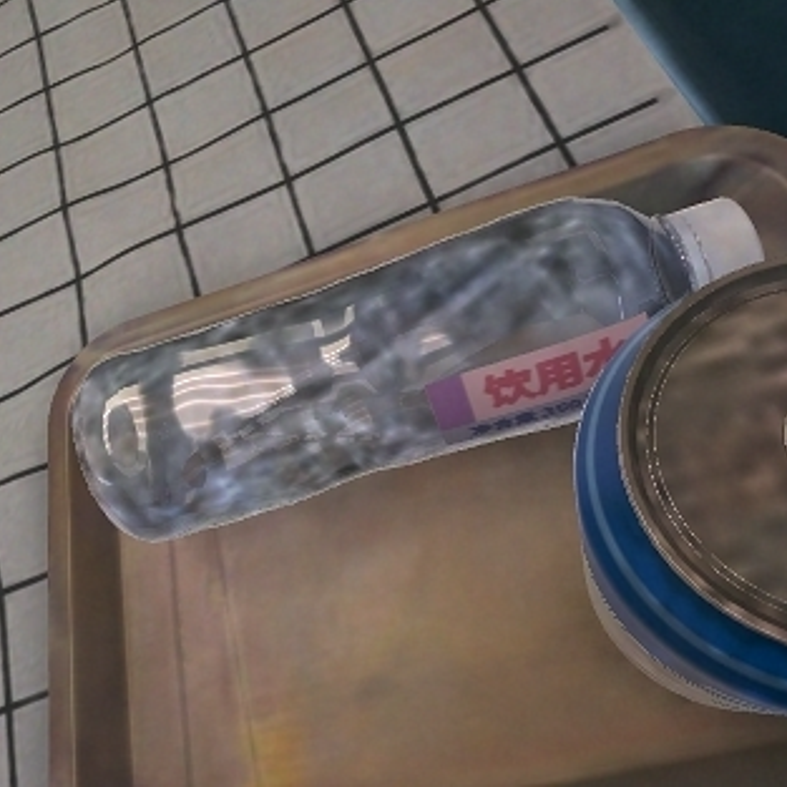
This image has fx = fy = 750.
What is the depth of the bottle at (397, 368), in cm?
18.5
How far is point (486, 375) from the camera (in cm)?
17.7
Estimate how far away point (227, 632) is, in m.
0.221
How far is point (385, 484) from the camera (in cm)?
22.4
